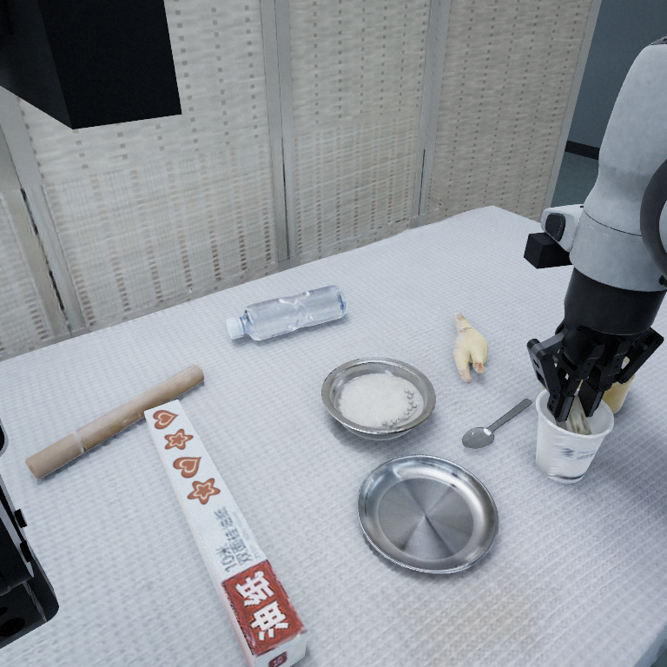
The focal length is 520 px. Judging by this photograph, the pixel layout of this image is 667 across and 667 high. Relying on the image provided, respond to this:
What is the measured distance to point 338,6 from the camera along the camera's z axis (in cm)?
98.3

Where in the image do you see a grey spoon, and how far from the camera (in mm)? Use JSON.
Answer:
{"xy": [482, 437], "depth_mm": 623}

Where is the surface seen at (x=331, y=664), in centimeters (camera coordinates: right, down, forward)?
(-0.2, 26.8, 42.4)

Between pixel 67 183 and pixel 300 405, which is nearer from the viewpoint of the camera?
pixel 300 405

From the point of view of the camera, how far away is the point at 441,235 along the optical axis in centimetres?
108.4

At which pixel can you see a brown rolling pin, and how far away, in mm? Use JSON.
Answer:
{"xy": [90, 435], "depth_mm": 602}

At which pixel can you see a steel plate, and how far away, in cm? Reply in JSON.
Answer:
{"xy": [460, 528], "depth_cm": 52.4}

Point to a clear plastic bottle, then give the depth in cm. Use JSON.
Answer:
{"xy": [274, 310], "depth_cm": 76.5}

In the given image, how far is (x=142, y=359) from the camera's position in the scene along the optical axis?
0.75m

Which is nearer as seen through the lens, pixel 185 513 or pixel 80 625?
pixel 80 625

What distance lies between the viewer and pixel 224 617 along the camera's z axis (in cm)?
45.6

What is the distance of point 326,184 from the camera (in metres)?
1.16

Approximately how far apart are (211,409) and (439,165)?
998 mm

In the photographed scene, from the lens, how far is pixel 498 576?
48.5cm

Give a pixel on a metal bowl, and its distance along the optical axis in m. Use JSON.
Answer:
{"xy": [364, 363], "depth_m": 0.682}

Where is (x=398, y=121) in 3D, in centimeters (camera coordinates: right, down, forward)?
(15.2, -49.8, 122.9)

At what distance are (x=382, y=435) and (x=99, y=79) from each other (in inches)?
20.69

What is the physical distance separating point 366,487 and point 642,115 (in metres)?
0.41

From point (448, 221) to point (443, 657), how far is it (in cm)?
89.0

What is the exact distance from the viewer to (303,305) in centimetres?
78.2

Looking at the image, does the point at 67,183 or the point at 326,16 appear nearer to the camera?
the point at 67,183

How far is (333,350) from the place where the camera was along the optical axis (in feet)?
2.52
